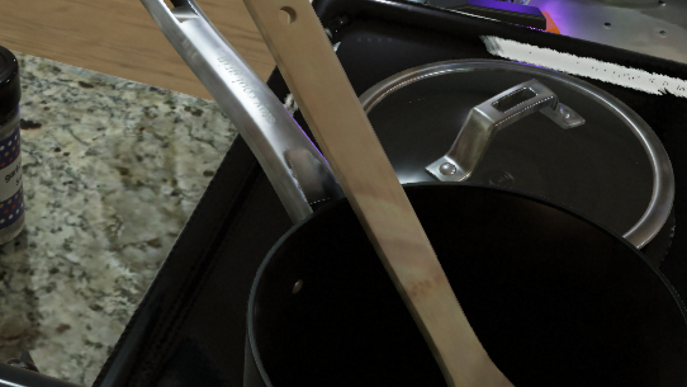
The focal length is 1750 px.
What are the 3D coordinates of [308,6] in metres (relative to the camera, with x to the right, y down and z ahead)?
(-0.015, -0.078, 0.734)

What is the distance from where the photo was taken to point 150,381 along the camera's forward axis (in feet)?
2.692

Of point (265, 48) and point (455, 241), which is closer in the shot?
point (455, 241)

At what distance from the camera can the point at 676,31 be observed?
135.3cm

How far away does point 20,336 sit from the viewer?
2.986 ft

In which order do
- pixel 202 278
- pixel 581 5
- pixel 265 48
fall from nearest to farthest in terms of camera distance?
pixel 202 278 < pixel 581 5 < pixel 265 48

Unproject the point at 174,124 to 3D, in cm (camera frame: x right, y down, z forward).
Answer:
(-10.2, -4.1, 105.1)

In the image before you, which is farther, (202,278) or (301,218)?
(202,278)

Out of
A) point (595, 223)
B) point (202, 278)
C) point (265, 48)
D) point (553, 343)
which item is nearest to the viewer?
point (595, 223)

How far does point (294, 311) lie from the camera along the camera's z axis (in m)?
0.751

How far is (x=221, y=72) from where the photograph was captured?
809mm

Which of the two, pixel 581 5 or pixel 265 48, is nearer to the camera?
pixel 581 5

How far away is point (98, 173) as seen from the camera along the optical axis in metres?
1.013

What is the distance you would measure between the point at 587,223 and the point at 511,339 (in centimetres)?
8.4

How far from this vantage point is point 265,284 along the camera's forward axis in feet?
2.315

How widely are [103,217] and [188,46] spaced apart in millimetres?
190

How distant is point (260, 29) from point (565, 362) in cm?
20.4

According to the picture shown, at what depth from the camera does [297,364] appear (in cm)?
77.7

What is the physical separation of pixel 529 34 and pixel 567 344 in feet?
1.002

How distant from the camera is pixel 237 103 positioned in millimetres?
796

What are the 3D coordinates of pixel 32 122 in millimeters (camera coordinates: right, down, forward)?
(-186, -43, 1043)

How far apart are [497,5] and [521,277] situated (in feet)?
1.871

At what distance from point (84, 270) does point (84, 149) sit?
104 mm
